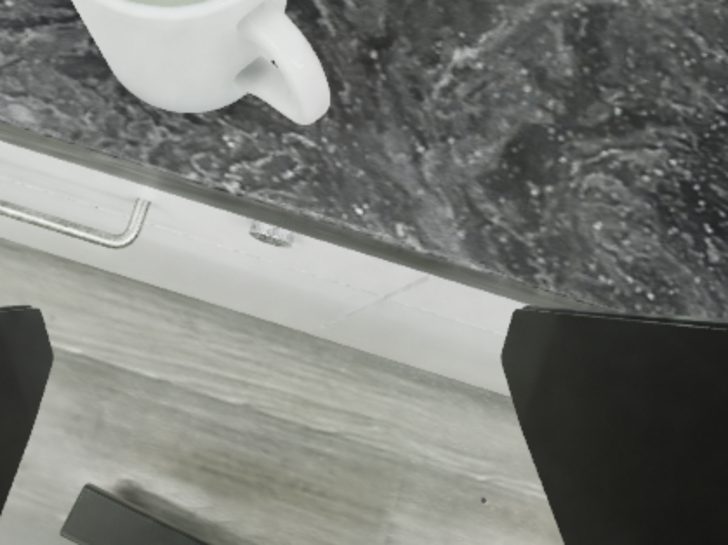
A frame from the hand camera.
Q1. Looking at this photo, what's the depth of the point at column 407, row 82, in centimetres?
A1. 28.0cm

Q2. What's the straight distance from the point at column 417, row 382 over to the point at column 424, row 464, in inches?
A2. 4.7in

